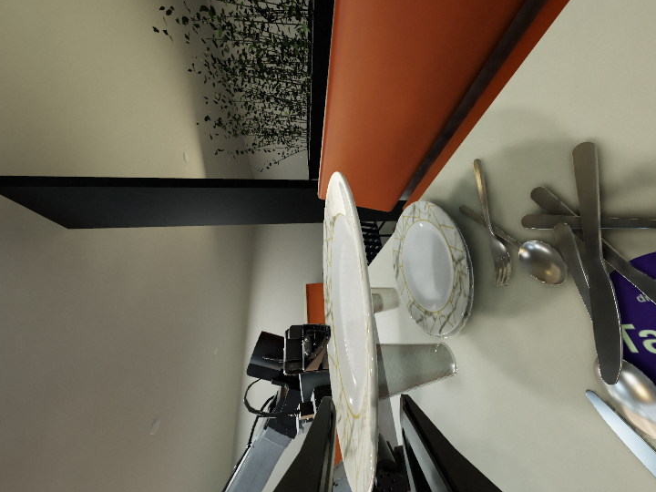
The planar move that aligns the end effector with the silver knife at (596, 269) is 8 inches right and 2 inches up.
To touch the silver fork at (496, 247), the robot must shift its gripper 8 inches right, 1 inch up and 8 inches forward.
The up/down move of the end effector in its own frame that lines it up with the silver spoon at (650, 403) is 2 inches down.
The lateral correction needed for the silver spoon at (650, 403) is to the right.
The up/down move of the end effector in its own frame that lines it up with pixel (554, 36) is 10 inches up.
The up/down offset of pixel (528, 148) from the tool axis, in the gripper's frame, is 6 inches up.
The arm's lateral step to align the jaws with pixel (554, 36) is 8 inches right.
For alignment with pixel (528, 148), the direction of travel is right.
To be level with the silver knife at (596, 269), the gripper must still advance 4 inches.
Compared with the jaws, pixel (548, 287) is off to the right.
